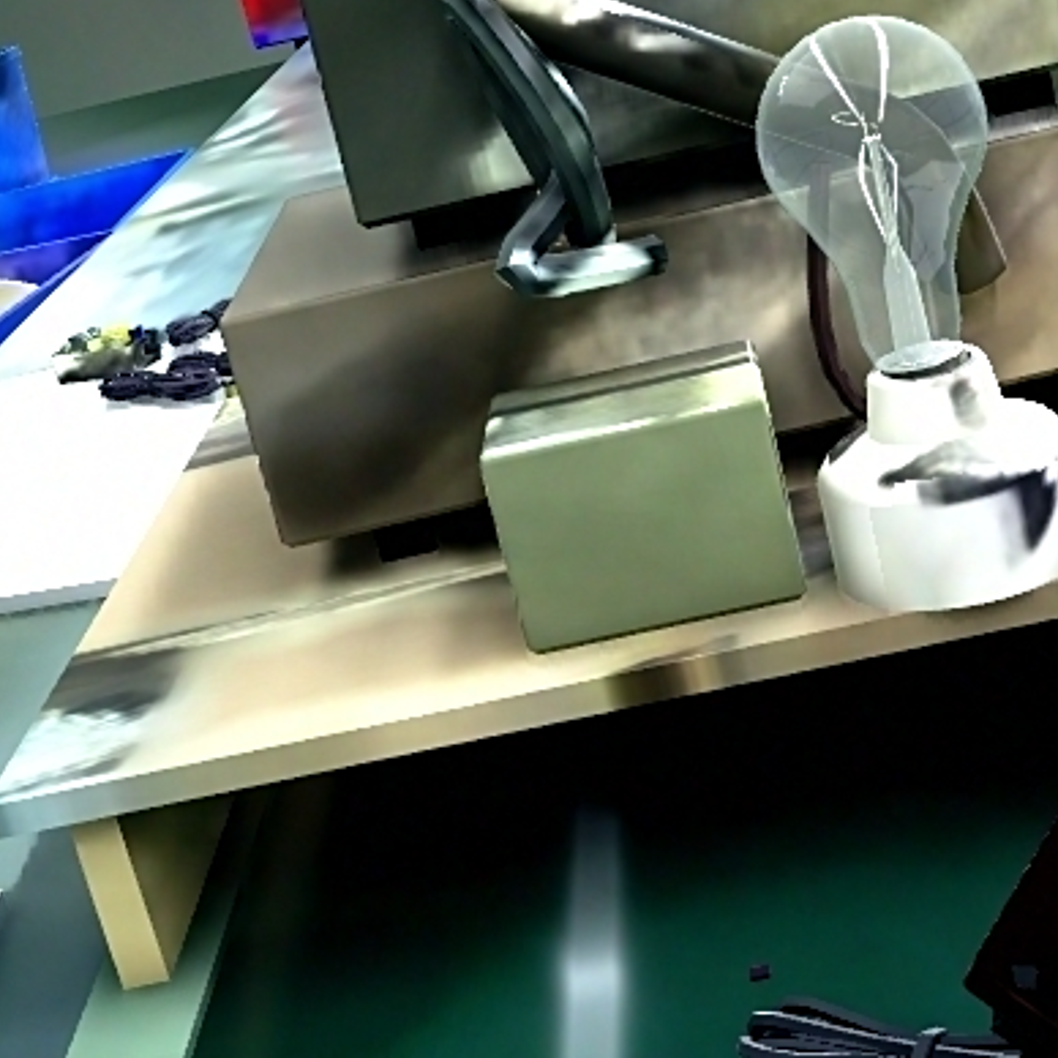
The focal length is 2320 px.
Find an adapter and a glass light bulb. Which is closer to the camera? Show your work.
Adapter: pixel (91, 364), depth ≈ 159.0 cm
Glass light bulb: pixel (830, 121), depth ≈ 67.2 cm
Depths: 67.2 < 159.0
Closer: glass light bulb
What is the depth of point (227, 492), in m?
1.012
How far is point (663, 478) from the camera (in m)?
0.731
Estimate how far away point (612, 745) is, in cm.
87.8
